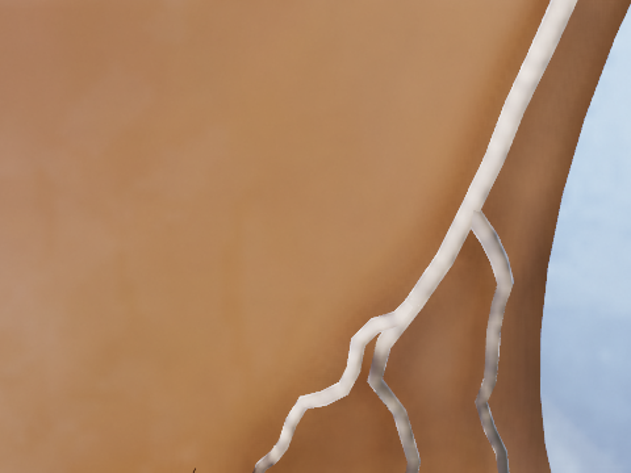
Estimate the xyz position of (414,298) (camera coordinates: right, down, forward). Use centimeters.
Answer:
(1.6, 1.0, 8.5)

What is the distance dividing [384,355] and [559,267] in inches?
1.29

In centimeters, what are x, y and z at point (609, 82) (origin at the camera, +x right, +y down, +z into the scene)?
(4.5, -2.4, 8.2)

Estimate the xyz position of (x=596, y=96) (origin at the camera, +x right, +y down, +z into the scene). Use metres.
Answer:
(0.044, -0.022, 0.084)

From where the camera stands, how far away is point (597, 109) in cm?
8.3

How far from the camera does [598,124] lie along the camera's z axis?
0.271 feet

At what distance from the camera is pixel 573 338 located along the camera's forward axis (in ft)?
0.286

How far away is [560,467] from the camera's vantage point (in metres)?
0.101

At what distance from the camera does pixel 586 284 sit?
8.3cm

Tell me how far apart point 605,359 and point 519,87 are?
4.3 cm

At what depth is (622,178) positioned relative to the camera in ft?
0.253

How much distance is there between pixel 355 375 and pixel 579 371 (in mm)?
36

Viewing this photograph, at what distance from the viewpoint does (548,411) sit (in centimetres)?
9.9

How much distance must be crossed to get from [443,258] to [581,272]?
0.070 ft

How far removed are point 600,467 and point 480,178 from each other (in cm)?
5.0

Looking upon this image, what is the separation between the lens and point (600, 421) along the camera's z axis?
0.275 feet

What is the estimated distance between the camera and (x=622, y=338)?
77 millimetres
